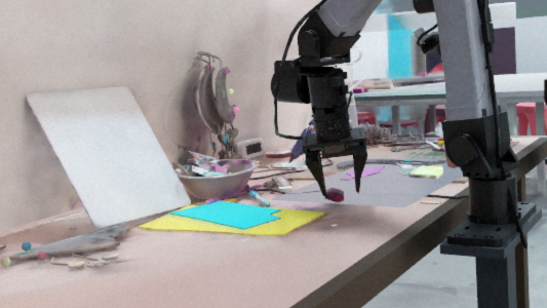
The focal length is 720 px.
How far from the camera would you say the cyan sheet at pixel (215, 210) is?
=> Roughly 121.6 cm from the viewpoint.
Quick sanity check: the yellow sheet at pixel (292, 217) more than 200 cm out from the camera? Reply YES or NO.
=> NO
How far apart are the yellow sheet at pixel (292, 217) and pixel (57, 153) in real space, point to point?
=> Approximately 38.5 cm.
